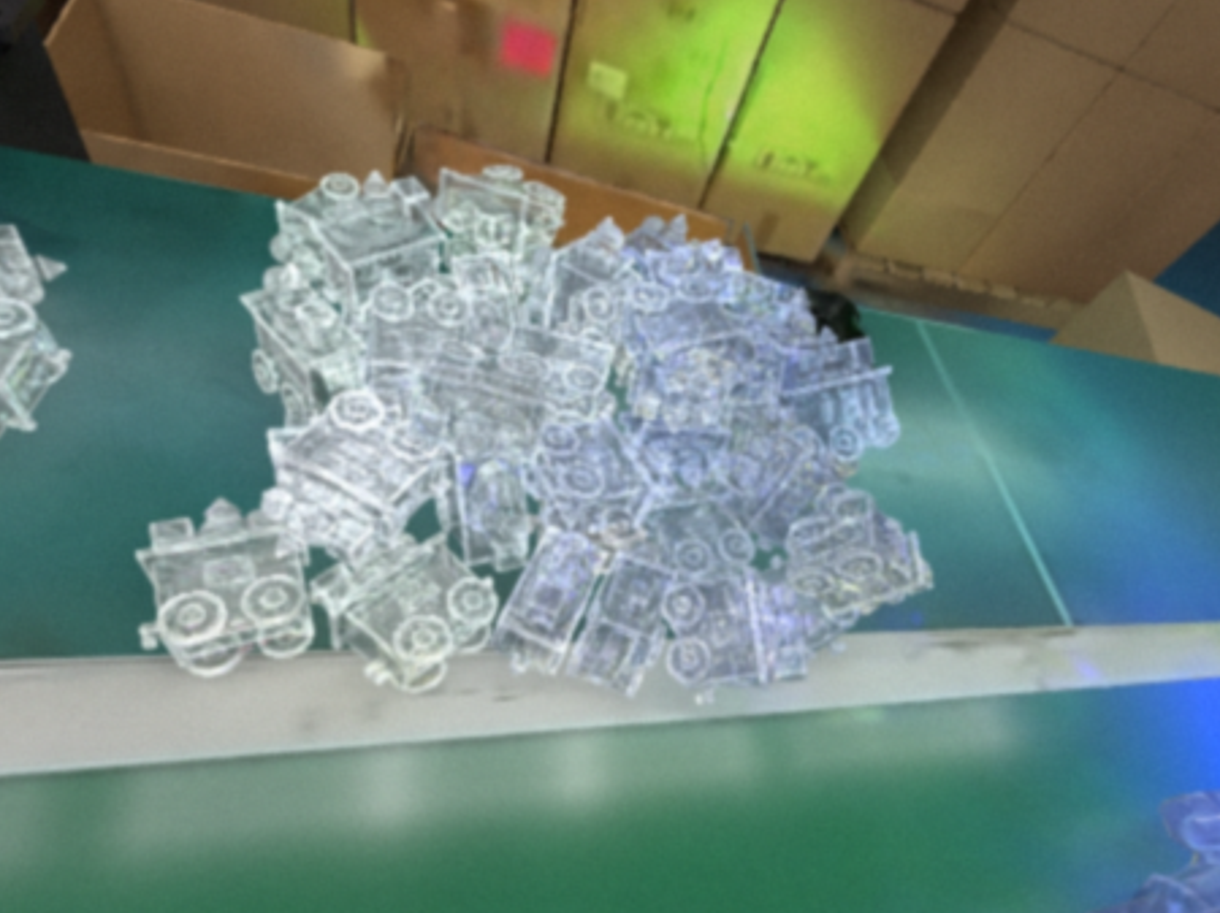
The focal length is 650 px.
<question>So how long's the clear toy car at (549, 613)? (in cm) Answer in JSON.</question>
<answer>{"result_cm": 7.0}</answer>
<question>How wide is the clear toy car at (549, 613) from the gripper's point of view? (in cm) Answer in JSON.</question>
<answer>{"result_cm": 3.1}</answer>
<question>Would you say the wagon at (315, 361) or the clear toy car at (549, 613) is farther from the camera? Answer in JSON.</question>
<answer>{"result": "wagon"}</answer>
